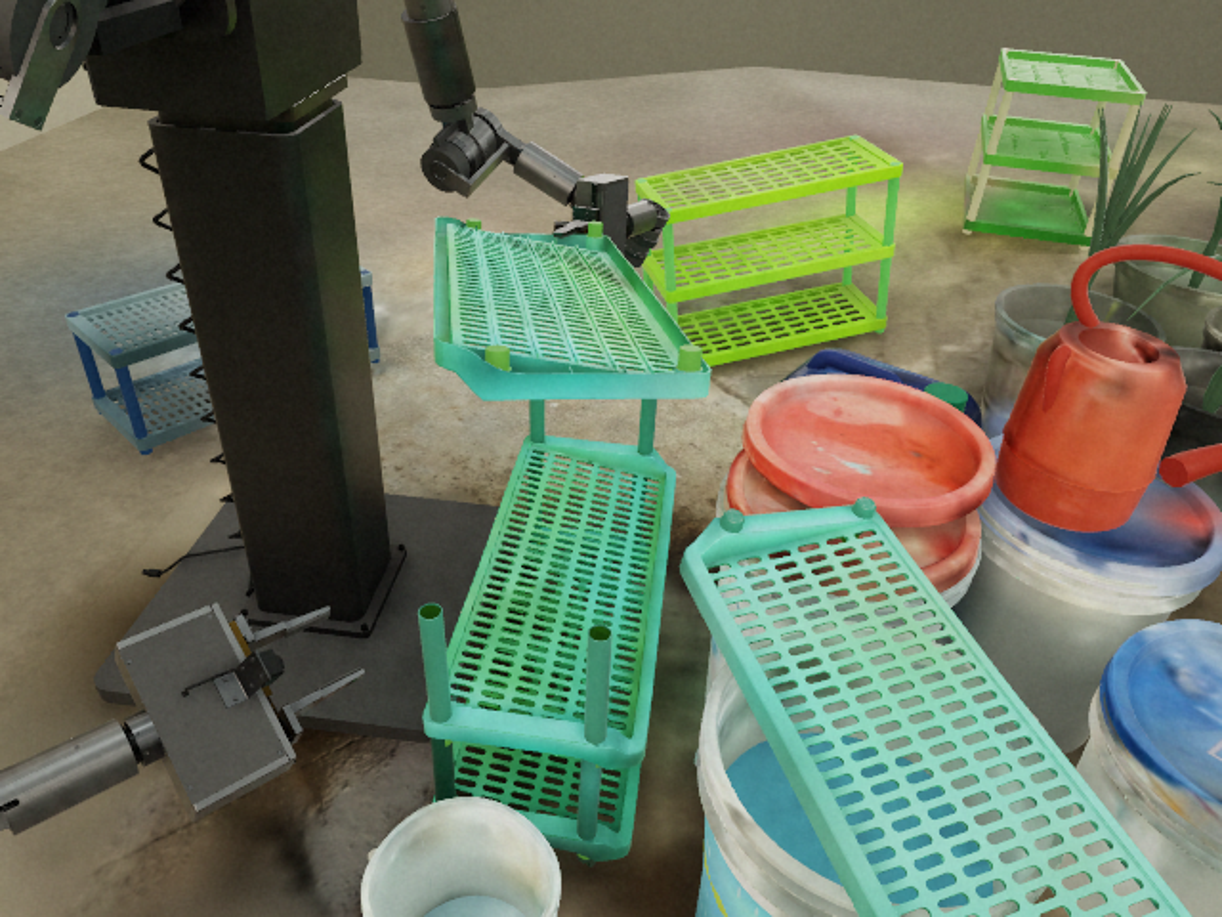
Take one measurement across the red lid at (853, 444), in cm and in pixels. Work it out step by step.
Actual size ~ 30.4 cm
Edges: (746, 418), (992, 479)
Apparent size = sqrt((992 - 746)**2 + (479 - 418)**2) = 253 px
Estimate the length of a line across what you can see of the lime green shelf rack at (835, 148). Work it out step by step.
Actual size ~ 43.5 cm
Edges: (759, 154), (798, 347)
Apparent size = sqrt((798 - 759)**2 + (347 - 154)**2) = 197 px
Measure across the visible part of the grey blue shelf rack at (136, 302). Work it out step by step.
Actual size ~ 29.6 cm
Edges: (123, 298), (165, 443)
Apparent size = sqrt((165 - 123)**2 + (443 - 298)**2) = 151 px
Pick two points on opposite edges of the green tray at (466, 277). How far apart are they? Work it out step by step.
Actual size ~ 24.4 cm
Edges: (433, 308), (666, 308)
Apparent size = 666 - 433 = 233 px
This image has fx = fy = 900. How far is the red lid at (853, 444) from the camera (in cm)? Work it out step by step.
Distance = focal length * actual size / apparent size = 900 * 30.4 / 253 = 108.1 cm
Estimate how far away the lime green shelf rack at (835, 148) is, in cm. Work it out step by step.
Distance = focal length * actual size / apparent size = 900 * 43.5 / 197 = 198.7 cm
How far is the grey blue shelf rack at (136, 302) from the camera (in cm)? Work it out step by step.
Distance = focal length * actual size / apparent size = 900 * 29.6 / 151 = 176.4 cm
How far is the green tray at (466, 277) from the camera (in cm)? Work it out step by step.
Distance = focal length * actual size / apparent size = 900 * 24.4 / 233 = 94.2 cm
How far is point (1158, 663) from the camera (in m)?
1.012
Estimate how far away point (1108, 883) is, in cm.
70.1
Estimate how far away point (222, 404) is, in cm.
111.3
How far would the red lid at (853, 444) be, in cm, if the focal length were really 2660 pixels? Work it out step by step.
Distance = focal length * actual size / apparent size = 2660 * 30.4 / 253 = 319.6 cm
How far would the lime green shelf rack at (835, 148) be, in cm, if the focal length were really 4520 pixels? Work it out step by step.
Distance = focal length * actual size / apparent size = 4520 * 43.5 / 197 = 998.1 cm
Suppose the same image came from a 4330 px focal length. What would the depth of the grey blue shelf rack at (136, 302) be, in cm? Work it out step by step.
Distance = focal length * actual size / apparent size = 4330 * 29.6 / 151 = 848.8 cm
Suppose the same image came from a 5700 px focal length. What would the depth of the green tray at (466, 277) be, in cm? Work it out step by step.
Distance = focal length * actual size / apparent size = 5700 * 24.4 / 233 = 596.9 cm
